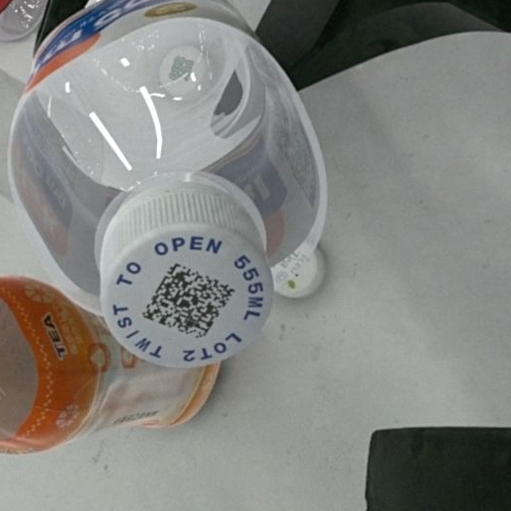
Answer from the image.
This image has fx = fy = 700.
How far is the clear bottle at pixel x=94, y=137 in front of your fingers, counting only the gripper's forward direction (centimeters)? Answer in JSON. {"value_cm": 6.2}
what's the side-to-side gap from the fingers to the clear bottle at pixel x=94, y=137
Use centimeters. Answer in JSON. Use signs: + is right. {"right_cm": -1.1}
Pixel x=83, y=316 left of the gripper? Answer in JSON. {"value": true}
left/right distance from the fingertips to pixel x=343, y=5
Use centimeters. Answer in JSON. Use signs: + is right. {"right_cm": 5.8}
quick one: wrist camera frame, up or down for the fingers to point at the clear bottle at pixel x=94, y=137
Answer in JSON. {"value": "up"}
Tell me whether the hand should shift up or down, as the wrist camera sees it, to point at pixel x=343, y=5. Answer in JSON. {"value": "up"}
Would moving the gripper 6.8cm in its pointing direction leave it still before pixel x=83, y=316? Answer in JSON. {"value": true}
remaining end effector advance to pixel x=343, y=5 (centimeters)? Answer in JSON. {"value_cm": 14.9}
